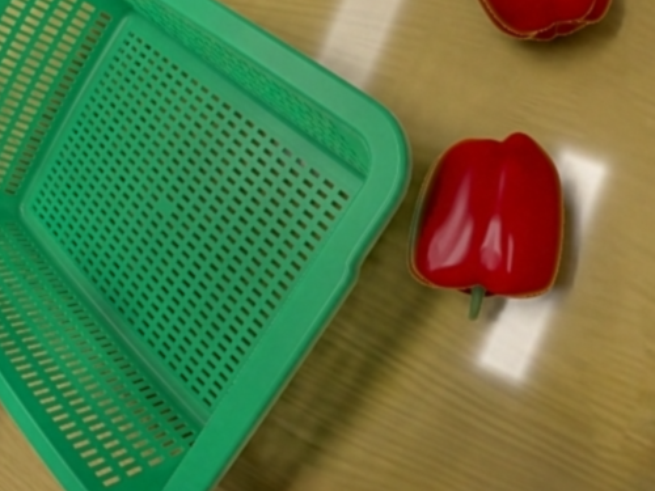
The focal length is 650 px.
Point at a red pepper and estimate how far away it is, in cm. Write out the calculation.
Location: (502, 244)
Endpoints: (411, 226), (563, 226)
Span in pixels = 563 - 411 = 152 px
Physical span: about 6.9 cm
Depth = focal length * physical span / span in pixels = 650 * 6.9 / 152 = 29.5 cm
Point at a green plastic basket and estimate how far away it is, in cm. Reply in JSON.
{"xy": [219, 37], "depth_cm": 28.6}
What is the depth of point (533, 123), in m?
0.342
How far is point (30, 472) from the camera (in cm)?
45.6
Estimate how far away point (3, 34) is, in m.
0.379
